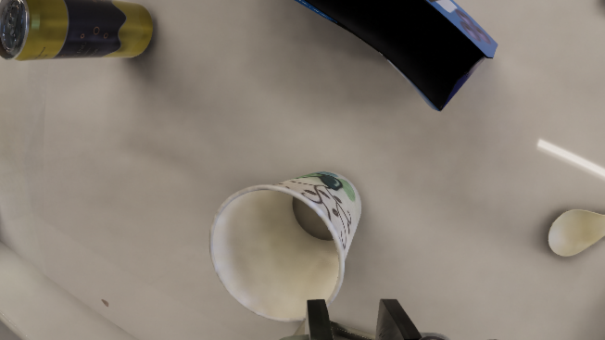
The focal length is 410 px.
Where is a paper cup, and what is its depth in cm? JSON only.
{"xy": [313, 217], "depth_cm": 34.3}
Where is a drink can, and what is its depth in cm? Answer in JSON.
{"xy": [129, 31], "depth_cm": 33.4}
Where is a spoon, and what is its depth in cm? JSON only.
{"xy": [581, 223], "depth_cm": 24.9}
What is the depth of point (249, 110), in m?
0.347
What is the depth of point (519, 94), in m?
0.249
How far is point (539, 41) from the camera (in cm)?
23.0
